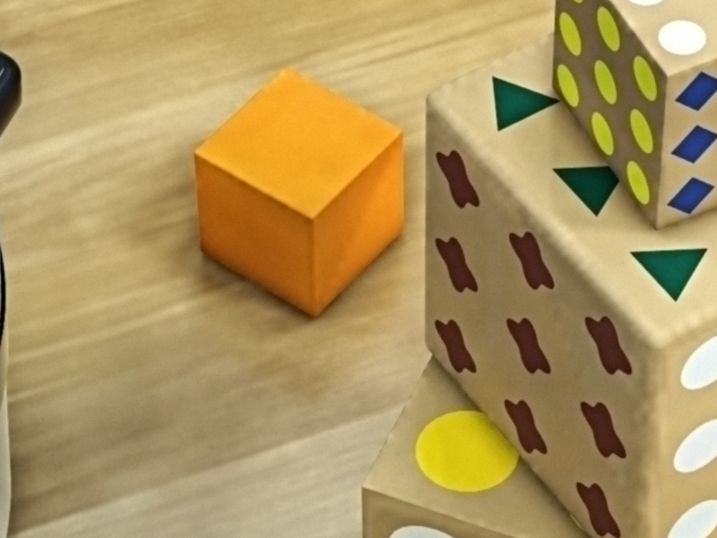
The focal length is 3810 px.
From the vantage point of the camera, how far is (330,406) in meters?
0.637

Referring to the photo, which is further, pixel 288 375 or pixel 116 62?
pixel 116 62

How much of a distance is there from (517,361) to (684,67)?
0.065 m

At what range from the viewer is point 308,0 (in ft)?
2.297

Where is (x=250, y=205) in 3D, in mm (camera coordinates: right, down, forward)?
(-18, -11, 639)

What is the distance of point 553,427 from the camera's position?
0.524 meters

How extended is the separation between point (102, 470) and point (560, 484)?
12.1cm

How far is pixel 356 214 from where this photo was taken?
64.3 centimetres

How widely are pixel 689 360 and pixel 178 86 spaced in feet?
0.701

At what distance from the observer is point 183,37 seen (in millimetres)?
694

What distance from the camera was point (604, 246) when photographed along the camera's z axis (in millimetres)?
495

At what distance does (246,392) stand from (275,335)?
0.013m

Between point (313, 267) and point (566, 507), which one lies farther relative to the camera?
point (313, 267)

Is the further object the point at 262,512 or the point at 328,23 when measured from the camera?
the point at 328,23

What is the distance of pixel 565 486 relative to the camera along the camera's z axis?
530mm

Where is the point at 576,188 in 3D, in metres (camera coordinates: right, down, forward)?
(0.029, -0.011, 0.502)

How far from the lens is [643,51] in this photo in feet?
1.571
